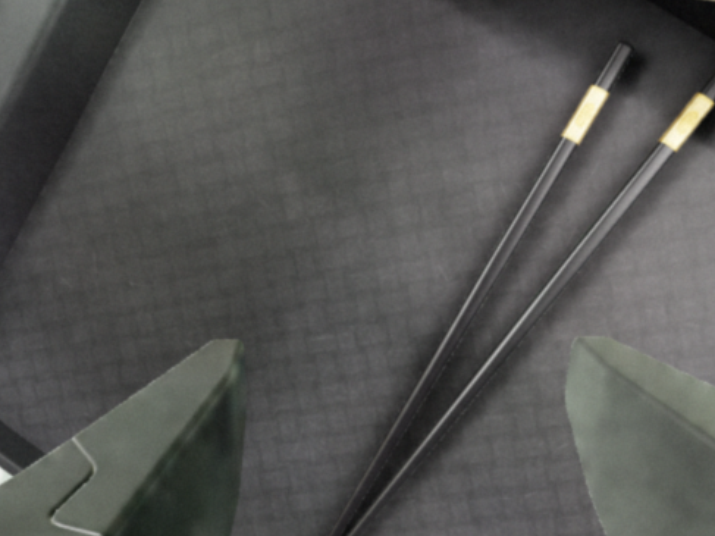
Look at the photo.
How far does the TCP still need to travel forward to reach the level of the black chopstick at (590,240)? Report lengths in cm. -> Around 17.5 centimeters to go.
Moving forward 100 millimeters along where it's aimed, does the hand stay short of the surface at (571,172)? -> yes
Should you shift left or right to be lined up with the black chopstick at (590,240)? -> Right, no doubt.
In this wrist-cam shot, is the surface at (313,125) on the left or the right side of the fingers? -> The surface at (313,125)? left.
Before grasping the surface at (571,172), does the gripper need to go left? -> no
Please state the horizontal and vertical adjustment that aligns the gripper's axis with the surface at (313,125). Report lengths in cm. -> You'd move 1.6 centimeters left and 1.4 centimeters down.
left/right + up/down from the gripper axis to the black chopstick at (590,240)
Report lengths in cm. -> It's 8.3 centimeters right and 4.6 centimeters down.
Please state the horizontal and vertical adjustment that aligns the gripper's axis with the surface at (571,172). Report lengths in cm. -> It's 7.8 centimeters right and 2.5 centimeters down in the gripper's frame.
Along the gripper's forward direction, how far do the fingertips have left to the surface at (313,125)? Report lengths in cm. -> Approximately 21.5 centimeters.
